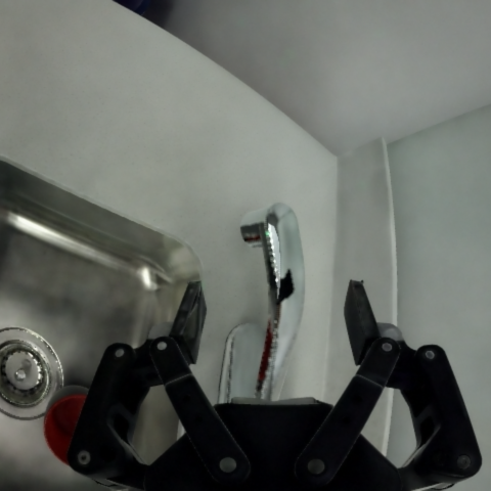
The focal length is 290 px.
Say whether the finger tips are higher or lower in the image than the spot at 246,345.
Higher
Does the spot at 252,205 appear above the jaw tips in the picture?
Yes
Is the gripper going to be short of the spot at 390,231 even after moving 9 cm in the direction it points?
Yes
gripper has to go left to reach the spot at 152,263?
Yes
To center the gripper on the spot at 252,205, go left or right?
Left
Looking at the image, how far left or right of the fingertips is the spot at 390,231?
Right 15.5 cm
